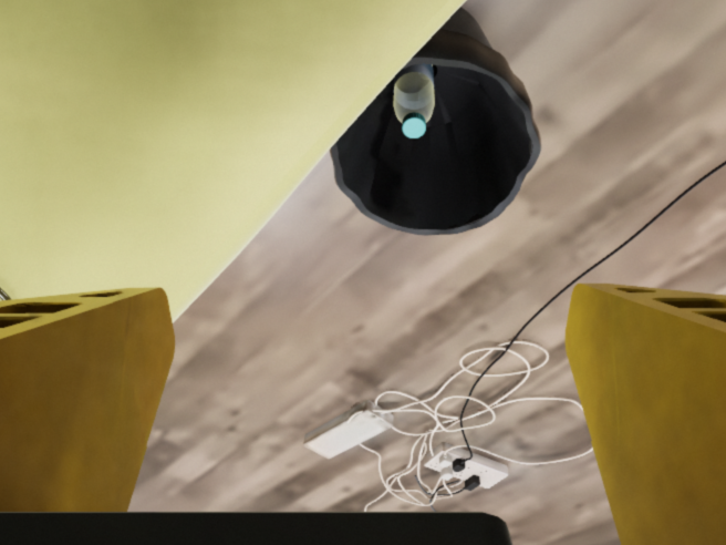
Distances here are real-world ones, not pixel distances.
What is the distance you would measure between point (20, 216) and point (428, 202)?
2.228 feet

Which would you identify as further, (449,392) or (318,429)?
(318,429)

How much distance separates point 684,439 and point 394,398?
1559 mm

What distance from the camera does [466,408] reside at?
5.313ft

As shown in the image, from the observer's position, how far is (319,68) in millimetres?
209

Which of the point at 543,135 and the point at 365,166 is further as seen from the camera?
the point at 543,135

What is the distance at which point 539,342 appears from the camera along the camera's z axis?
4.688 ft

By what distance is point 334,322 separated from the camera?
1.42 metres

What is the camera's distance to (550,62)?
3.208ft

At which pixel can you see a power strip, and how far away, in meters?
(487, 475), 1.782 meters

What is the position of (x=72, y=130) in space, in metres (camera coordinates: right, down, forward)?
(-0.106, -0.052, 0.231)

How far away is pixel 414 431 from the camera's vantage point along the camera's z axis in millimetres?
1707

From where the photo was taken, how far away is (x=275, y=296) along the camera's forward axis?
54.21 inches

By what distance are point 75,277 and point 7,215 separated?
0.04 m

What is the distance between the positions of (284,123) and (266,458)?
1.75 meters

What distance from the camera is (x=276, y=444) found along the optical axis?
1794mm

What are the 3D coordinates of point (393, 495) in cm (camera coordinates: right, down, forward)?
(9.6, 69.9, 196.1)

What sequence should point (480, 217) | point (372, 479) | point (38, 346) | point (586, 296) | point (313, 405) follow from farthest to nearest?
point (372, 479)
point (313, 405)
point (480, 217)
point (586, 296)
point (38, 346)
